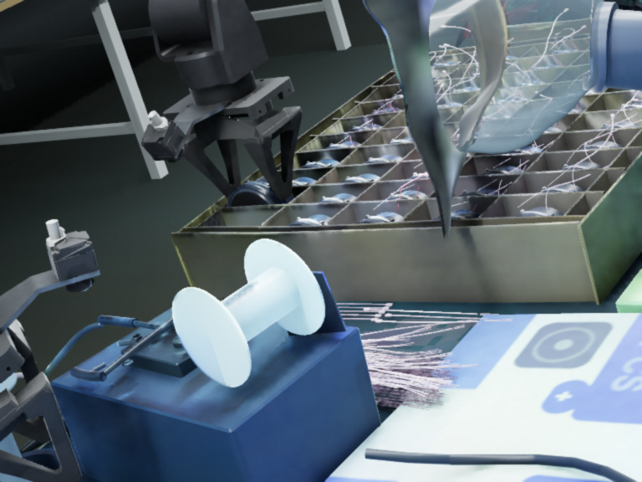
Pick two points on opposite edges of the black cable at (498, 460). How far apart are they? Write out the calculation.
True size ≈ 15.7 cm
Edges: (366, 449), (618, 471)
Size in the image = sqrt((618 - 366)^2 + (471 - 449)^2) = 253 px
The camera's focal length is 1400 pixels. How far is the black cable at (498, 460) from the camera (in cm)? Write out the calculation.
Distance = focal length * true size / size in the image = 1400 * 15.7 / 253 = 86.9 cm
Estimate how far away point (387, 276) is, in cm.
112.3
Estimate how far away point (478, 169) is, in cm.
120.1
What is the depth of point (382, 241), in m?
1.104
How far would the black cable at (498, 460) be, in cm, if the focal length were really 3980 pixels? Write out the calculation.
Distance = focal length * true size / size in the image = 3980 * 15.7 / 253 = 247.0 cm
